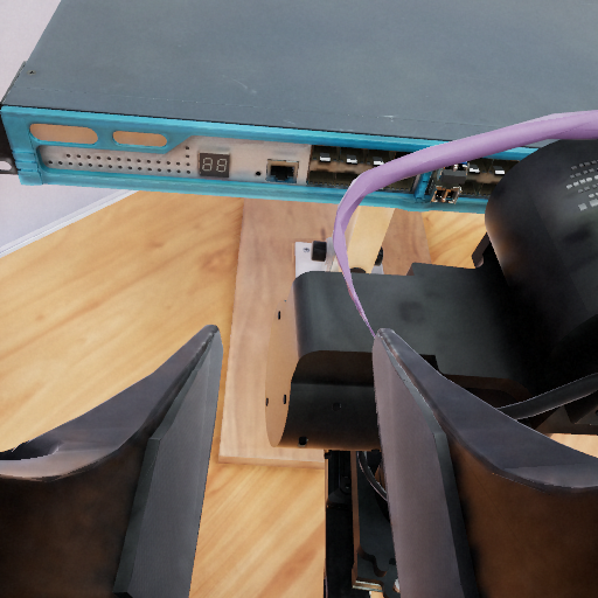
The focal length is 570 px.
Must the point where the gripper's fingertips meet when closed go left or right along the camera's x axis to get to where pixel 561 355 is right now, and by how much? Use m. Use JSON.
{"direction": "right", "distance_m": 0.075}

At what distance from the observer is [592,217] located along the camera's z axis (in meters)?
0.163

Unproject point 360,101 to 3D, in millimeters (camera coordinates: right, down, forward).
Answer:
(33, -106, 307)

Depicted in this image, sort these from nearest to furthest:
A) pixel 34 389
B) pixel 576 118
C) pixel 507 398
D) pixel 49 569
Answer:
pixel 49 569, pixel 576 118, pixel 507 398, pixel 34 389

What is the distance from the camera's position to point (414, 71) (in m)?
0.334

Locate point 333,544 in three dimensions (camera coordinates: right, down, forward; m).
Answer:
(0.017, 0.122, 0.282)

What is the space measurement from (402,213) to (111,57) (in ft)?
1.576

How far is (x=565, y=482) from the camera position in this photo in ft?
0.180

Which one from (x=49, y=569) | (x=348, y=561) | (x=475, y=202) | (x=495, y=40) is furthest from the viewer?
(x=495, y=40)

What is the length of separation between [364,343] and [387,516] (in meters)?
0.126

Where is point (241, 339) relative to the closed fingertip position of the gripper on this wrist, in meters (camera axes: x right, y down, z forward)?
(-0.057, 0.034, 0.421)

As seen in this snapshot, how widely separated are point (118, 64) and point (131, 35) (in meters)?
0.033

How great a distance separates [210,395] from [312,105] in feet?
0.680

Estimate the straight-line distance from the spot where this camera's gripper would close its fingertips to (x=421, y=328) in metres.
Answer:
0.065

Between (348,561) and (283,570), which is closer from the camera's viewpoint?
(348,561)

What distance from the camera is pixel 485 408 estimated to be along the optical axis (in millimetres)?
93

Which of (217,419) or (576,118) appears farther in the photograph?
(217,419)

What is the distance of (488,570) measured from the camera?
7.0cm

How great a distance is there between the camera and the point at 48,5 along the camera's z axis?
0.534m

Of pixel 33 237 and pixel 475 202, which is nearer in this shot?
pixel 475 202

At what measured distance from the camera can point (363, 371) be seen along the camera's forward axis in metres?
0.193

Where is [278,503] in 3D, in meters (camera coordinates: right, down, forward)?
(-0.017, 0.171, 0.476)

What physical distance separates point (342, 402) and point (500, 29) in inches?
12.17

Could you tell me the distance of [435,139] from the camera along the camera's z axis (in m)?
0.291

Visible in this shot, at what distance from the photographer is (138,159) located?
295 millimetres

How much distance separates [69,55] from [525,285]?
0.863ft

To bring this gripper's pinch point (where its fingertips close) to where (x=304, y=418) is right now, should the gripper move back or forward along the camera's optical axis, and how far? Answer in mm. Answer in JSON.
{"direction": "forward", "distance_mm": 54}
